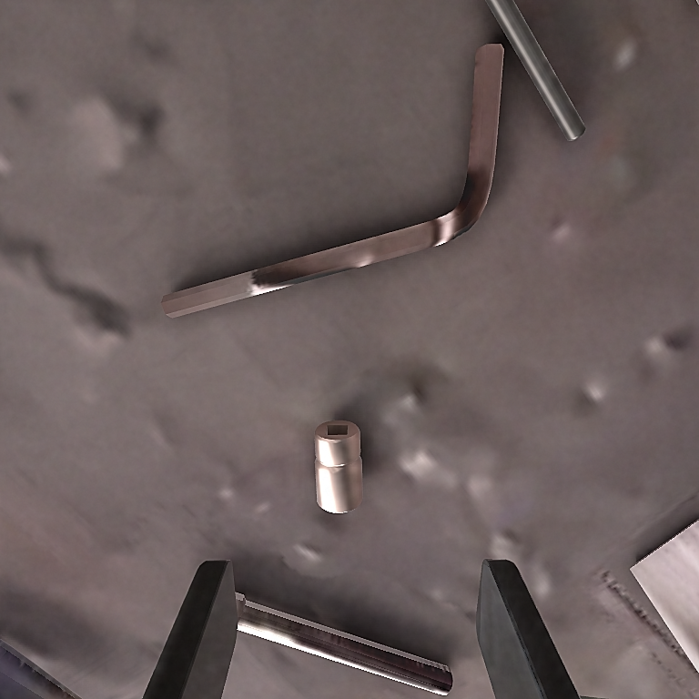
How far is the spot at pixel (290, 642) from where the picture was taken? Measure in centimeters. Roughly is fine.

15 cm

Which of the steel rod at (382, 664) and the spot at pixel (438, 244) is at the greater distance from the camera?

the steel rod at (382, 664)

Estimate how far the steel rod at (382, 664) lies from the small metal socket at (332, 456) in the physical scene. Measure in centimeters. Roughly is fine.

9 cm

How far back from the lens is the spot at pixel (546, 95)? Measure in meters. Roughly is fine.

0.10 m

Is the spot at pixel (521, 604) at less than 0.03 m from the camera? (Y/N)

N

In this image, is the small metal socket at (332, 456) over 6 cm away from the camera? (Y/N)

Y

